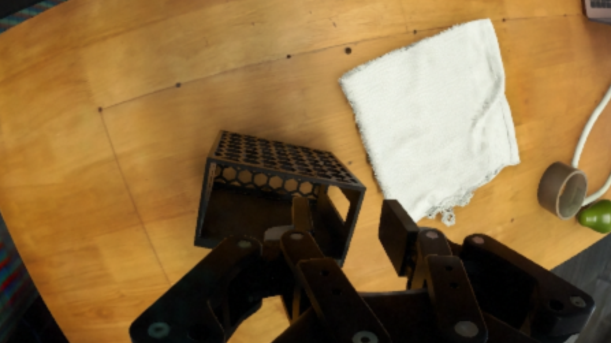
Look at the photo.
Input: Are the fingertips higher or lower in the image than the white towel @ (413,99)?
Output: In the image, the fingertips appear lower than the white towel @ (413,99).
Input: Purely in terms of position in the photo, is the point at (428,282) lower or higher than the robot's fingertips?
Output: The point at (428,282) is lower in the photo.
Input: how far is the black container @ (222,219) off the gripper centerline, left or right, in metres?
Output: 0.088 metres to the left to line up with the black container @ (222,219).
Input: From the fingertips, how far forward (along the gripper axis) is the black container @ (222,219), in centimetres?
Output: About 14.7 centimetres.
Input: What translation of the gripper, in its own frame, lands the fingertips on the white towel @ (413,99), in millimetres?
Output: The hand-frame displacement from the fingertips to the white towel @ (413,99) is 127 millimetres to the right, 30 millimetres up and 246 millimetres forward.
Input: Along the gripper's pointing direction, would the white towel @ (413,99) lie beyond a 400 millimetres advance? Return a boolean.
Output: false
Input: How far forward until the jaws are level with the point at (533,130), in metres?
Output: Still 0.276 metres.
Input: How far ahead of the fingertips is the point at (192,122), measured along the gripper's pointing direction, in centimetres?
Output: 23.5 centimetres forward.
